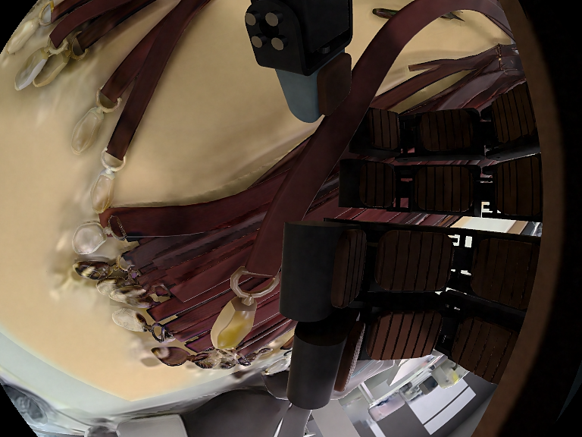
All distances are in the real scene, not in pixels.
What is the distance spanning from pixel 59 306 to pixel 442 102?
1.636ft

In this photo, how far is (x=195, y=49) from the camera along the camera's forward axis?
120 millimetres

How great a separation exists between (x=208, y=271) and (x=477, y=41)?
0.46 m

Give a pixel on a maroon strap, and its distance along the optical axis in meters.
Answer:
(233, 315), 0.093 meters

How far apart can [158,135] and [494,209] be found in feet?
0.66

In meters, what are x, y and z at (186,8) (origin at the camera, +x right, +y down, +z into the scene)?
(-0.069, -0.138, 0.096)

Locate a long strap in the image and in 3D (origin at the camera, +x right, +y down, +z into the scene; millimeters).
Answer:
[145, 2], at (-95, -141, 80)

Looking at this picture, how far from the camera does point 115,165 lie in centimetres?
13.5

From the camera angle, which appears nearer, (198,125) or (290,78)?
(290,78)

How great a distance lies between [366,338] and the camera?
0.06 meters

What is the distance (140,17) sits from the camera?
0.09 metres

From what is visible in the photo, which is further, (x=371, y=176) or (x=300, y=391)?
(x=371, y=176)

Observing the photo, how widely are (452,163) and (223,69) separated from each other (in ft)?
0.80

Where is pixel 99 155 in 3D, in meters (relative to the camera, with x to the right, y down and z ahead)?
(-0.143, -0.047, 0.126)

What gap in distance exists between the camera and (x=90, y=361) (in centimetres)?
21.1

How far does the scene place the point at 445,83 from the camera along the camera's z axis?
0.21 meters

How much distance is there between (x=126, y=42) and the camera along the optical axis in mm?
95

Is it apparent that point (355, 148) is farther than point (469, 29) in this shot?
No

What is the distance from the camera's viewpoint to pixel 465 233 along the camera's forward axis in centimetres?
6.1
